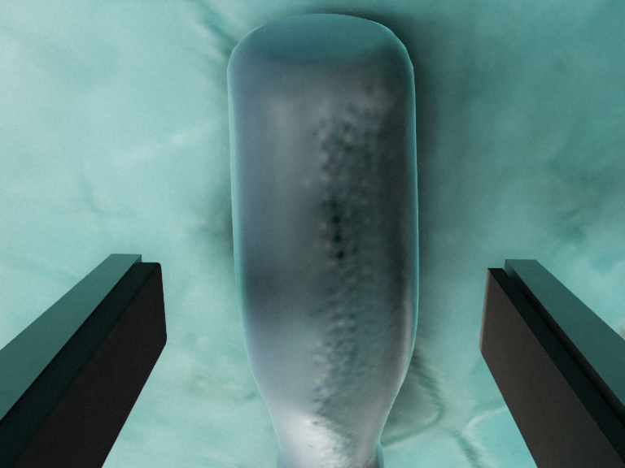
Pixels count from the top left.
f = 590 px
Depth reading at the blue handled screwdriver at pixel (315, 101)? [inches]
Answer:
2.2
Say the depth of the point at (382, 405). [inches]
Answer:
3.4
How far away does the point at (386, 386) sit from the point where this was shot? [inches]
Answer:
3.2
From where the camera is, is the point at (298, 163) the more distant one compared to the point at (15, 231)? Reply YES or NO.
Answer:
NO
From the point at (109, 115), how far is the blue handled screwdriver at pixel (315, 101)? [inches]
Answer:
1.4
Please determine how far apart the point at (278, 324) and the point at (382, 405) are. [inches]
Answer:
0.9
